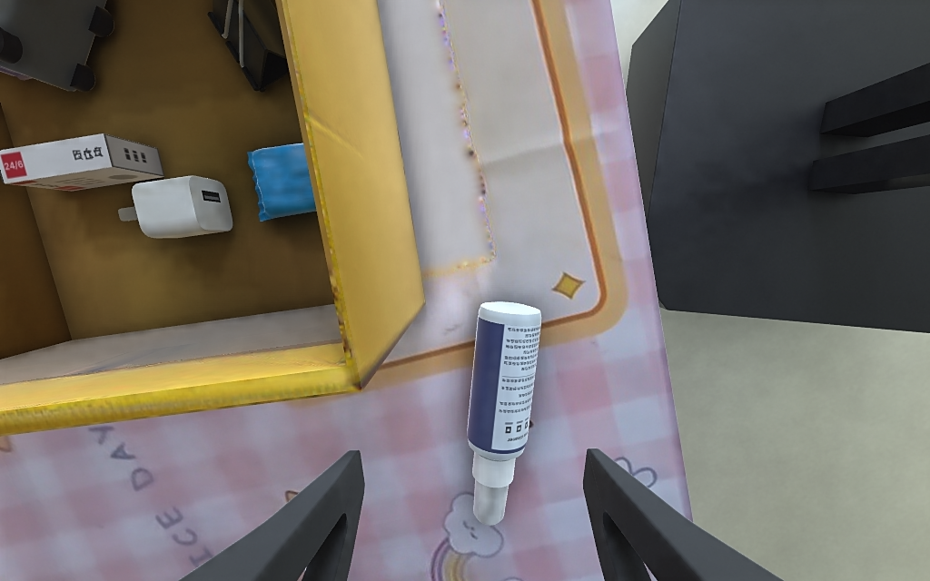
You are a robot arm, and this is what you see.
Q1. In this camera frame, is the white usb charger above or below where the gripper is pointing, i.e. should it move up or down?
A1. Up

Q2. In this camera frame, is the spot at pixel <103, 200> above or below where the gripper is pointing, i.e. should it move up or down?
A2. Up

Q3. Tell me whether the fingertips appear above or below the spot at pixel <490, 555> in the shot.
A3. Above

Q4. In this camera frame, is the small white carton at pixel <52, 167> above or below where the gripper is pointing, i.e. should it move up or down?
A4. Up

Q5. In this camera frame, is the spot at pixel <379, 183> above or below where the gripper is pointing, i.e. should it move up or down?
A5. Up

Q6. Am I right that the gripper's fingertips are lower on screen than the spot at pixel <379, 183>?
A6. Yes

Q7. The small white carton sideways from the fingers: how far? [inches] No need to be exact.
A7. Left: 7 in

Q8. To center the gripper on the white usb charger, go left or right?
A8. Left

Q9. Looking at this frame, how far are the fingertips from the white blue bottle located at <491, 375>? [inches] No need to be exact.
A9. 3 in

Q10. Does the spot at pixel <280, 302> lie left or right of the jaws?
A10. Left

